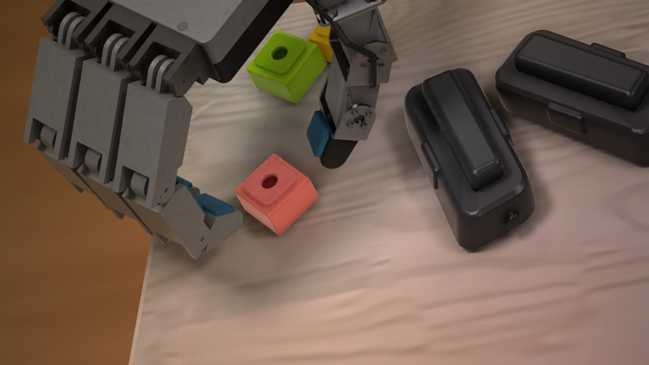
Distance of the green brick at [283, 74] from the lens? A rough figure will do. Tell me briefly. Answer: The green brick at [283, 74] is at a depth of 1.4 m.
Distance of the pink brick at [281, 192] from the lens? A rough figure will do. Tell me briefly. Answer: The pink brick at [281, 192] is at a depth of 1.3 m.
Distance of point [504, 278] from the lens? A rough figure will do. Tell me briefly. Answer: Point [504, 278] is at a depth of 1.3 m.
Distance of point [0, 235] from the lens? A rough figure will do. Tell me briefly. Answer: Point [0, 235] is at a depth of 2.5 m.
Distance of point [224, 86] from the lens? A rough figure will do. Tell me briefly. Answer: Point [224, 86] is at a depth of 1.4 m.
